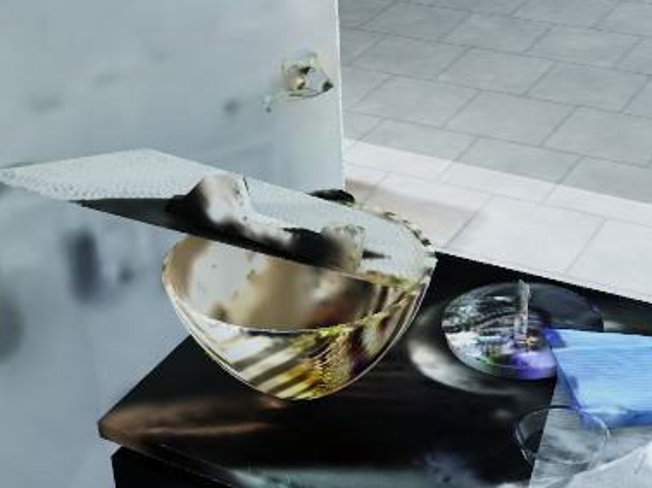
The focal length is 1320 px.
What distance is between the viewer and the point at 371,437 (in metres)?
1.42

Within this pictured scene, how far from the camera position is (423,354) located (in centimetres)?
154.2

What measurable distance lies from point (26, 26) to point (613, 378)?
846 millimetres

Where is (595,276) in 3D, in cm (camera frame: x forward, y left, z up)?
(305.9, -62.8, -7.6)

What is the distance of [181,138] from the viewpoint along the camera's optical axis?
6.052 feet

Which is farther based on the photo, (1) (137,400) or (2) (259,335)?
(1) (137,400)

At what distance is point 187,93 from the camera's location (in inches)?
71.63

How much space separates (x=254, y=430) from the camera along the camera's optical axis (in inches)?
56.54

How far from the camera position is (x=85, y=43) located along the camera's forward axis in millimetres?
1714

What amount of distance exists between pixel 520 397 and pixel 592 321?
5.90 inches

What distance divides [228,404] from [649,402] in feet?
1.51

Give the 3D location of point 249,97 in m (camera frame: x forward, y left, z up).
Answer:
(1.872, 0.109, 0.209)

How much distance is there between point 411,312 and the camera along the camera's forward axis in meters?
1.38

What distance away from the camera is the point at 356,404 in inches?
57.72

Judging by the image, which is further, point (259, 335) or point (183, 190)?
point (183, 190)

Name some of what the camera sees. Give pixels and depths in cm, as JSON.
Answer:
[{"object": "flat grey slab", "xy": [297, 240], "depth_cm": 142.6}, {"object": "small clear container", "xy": [578, 433], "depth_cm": 139.6}, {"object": "blue cloth", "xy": [604, 387], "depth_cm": 142.6}]

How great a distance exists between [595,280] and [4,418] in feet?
5.21

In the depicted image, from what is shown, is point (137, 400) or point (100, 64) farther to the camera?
point (100, 64)
